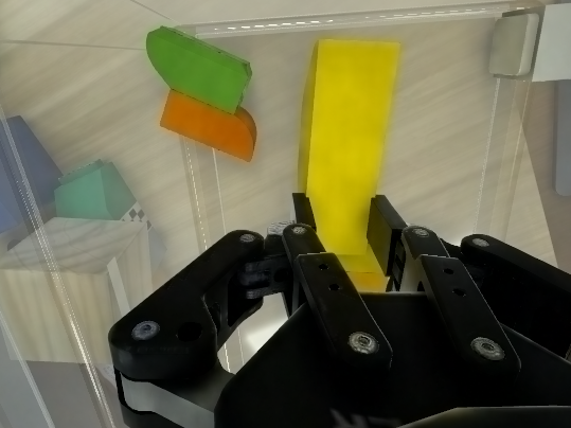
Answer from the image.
gripper translation to the white block located at (557, 32) - 3.8 inches to the right, 3.2 inches up, 0.6 inches forward
